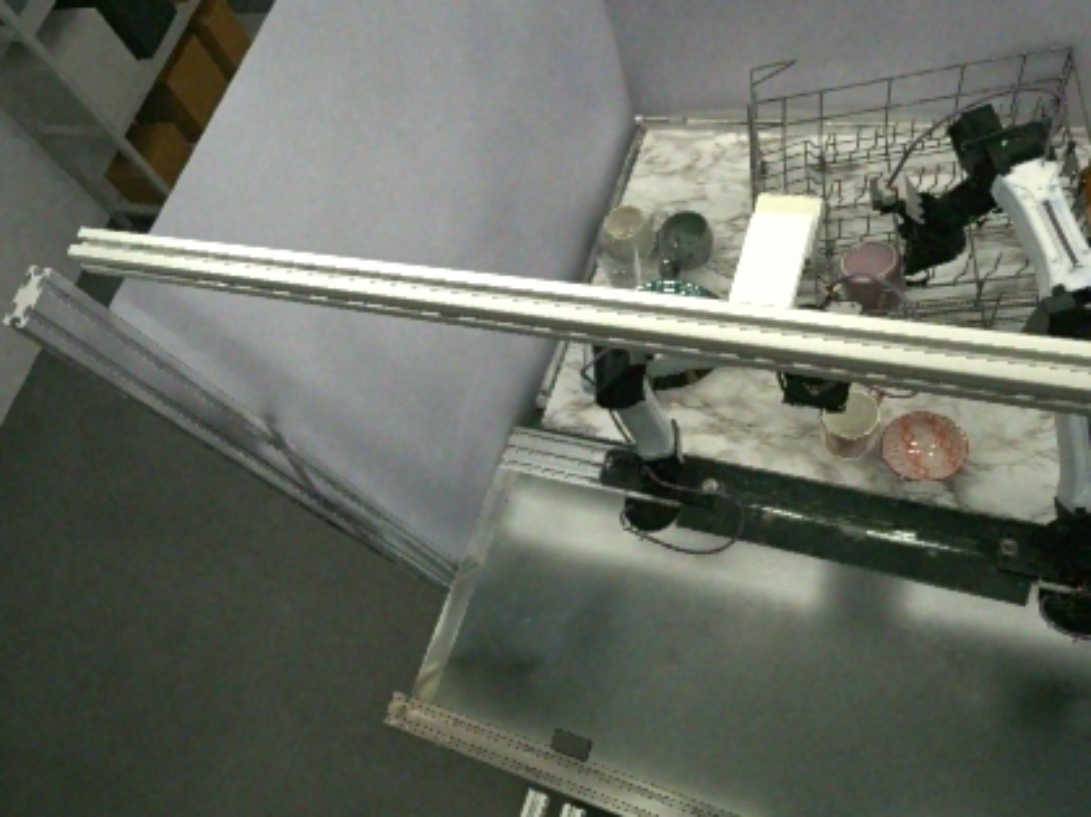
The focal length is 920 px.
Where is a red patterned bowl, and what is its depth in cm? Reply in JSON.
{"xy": [925, 461], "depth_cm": 143.9}
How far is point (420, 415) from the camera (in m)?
1.442
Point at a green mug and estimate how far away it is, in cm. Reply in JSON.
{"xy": [678, 256], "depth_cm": 169.2}
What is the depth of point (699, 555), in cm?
151.6
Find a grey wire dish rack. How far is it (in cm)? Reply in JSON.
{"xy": [761, 170], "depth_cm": 172.9}
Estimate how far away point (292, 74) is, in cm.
104.7
